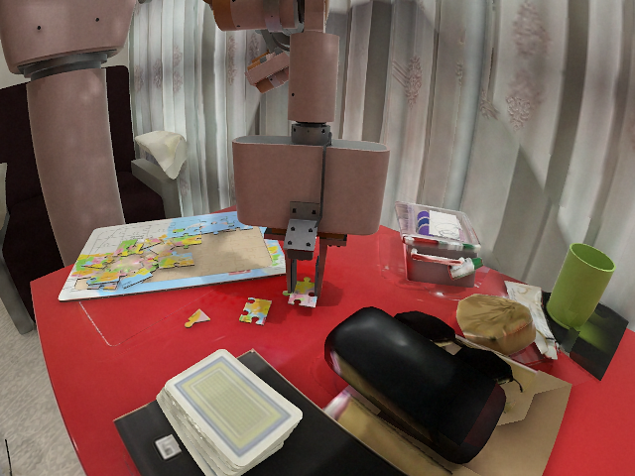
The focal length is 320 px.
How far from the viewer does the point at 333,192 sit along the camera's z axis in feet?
0.938

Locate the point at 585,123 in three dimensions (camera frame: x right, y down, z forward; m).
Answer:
(0.376, -0.160, 0.321)

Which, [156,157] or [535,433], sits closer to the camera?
[535,433]

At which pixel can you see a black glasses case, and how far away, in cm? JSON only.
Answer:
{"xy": [460, 394], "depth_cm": 19.6}

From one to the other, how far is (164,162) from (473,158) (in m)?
1.033

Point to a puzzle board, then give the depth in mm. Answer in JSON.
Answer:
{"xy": [248, 247], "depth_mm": 473}

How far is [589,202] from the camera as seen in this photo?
0.350 m

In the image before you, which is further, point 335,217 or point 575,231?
point 575,231

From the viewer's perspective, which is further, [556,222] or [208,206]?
[208,206]

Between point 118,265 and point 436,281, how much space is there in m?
0.446

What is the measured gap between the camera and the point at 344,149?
266 millimetres

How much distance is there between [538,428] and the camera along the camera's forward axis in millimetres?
194

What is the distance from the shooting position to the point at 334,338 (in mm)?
253

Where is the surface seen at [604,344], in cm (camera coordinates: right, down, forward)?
(36.3, 13.5, 27.8)

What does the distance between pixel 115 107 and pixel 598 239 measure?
1.761m

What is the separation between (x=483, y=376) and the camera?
0.212 meters

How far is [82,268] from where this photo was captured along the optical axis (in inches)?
15.32

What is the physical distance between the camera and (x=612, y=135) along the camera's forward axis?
0.296 metres

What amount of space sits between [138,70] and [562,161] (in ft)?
6.187
